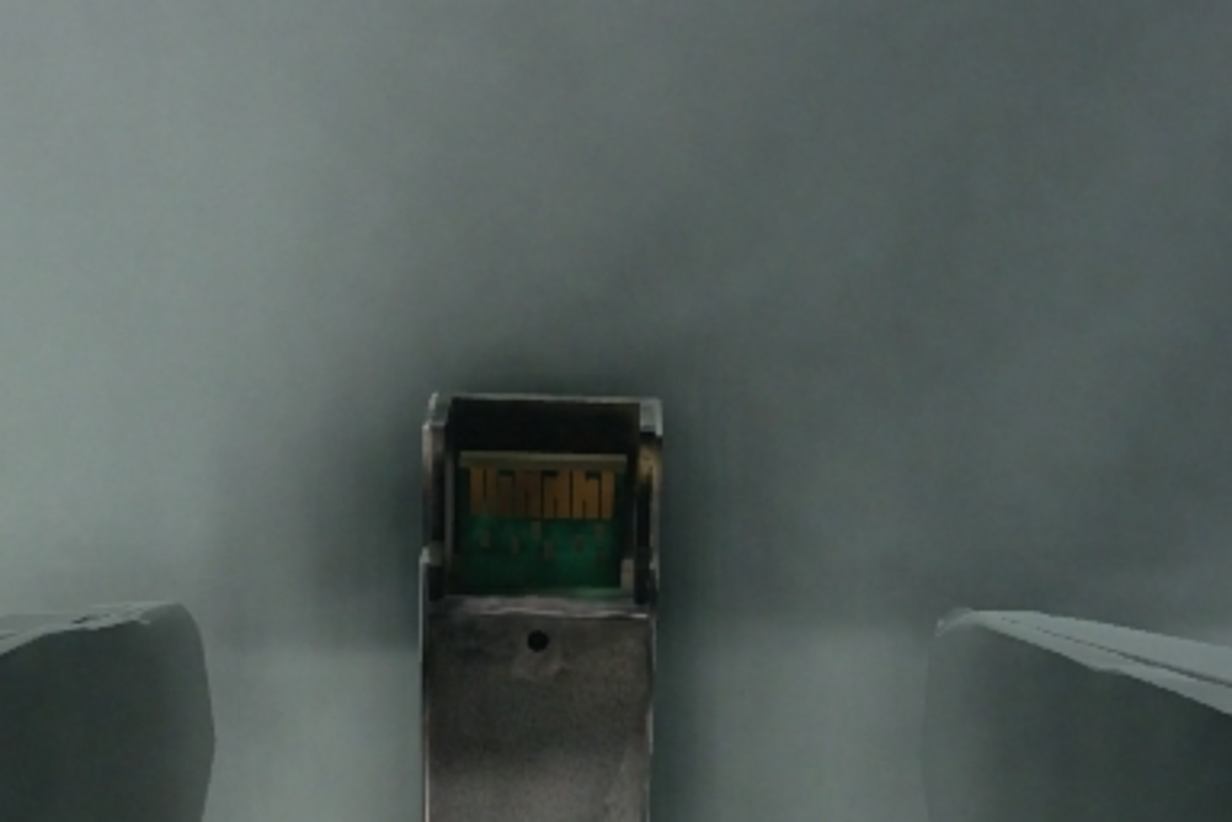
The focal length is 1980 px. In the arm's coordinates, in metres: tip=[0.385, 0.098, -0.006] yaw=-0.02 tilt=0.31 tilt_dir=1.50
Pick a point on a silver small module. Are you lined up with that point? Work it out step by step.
Silver small module: at (548, 561)
Spot straight below the gripper: (567, 521)
Offset right in the picture ≈ -0.001 m
Offset up in the picture ≈ -0.003 m
Picture right, in the arm's axes = (cos(yaw), sin(yaw)) = (cos(-0.02), sin(-0.02)) = (1.000, -0.020)
Picture up, in the arm's axes = (-sin(yaw), cos(yaw)) = (0.020, 1.000)
Move = offset right · picture right + offset up · picture up = -0.001 · (1.000, -0.020) + (-0.003) · (0.020, 1.000) = (-0.001, -0.003) m
New position = tip + move = (0.385, 0.098) + (-0.001, -0.003) = (0.384, 0.095) m
Length of the move = √((-0.001)² + (-0.003)²) = 0.003 m
Lined up (within 0.02 m)? 0.003 < 0.02, so yes
